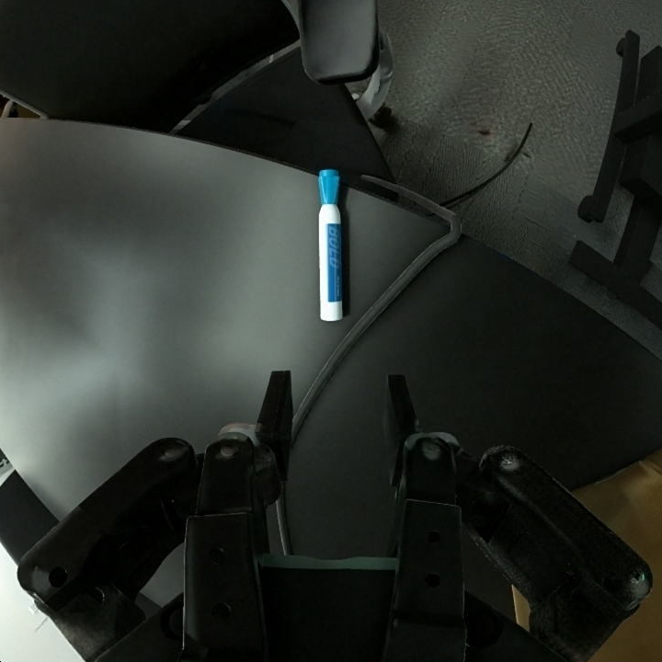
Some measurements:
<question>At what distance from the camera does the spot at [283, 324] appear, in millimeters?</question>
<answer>299mm</answer>
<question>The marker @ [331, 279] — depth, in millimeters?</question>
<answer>258mm</answer>
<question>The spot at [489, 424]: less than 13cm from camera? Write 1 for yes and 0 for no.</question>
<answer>0</answer>
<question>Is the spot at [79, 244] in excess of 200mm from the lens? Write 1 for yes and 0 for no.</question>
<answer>1</answer>
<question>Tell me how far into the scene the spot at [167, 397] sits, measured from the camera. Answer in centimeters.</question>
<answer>36.6cm</answer>
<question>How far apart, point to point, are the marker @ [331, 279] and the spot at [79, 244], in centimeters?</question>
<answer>37.3cm</answer>
